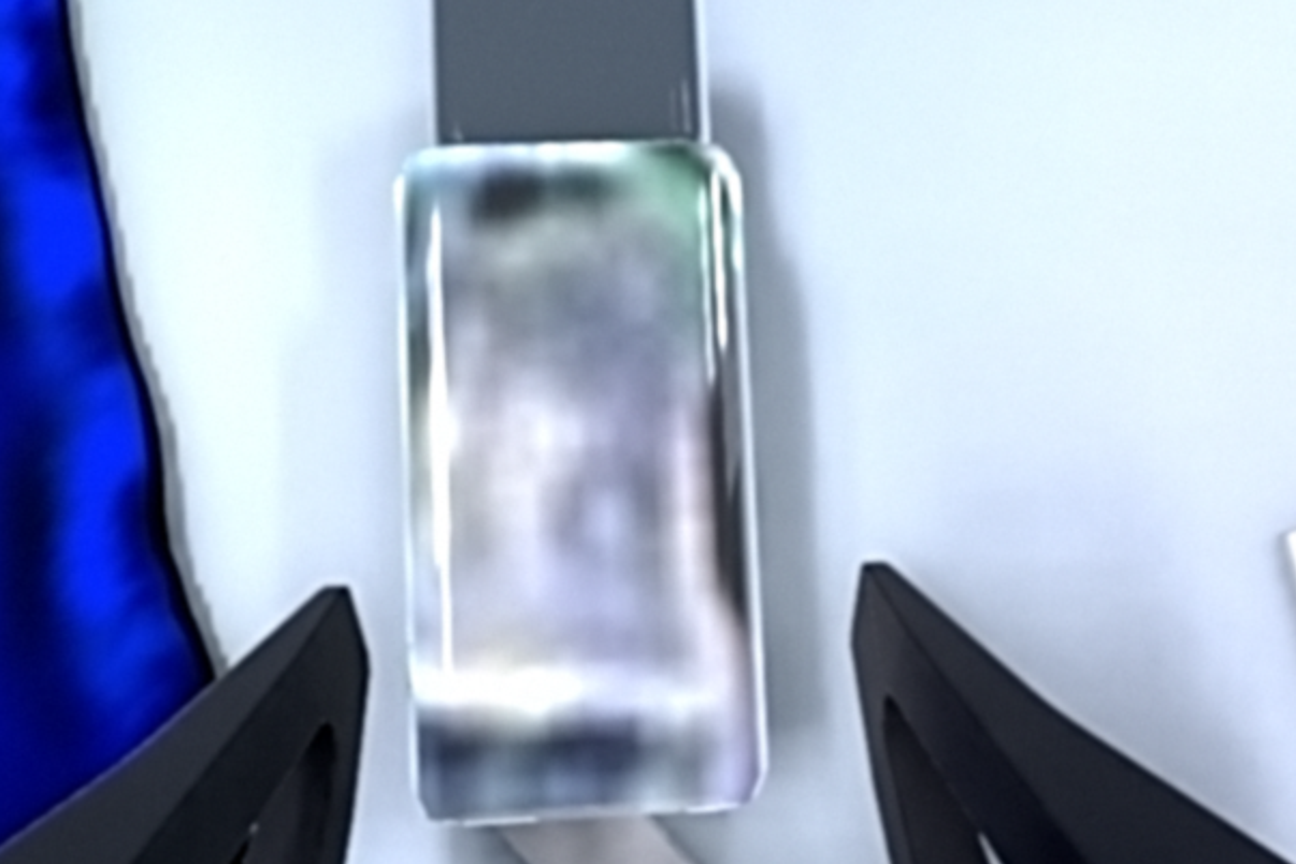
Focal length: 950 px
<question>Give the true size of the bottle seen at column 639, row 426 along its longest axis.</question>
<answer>Around 6.9 centimetres</answer>
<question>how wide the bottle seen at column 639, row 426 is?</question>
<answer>Around 3.7 centimetres</answer>
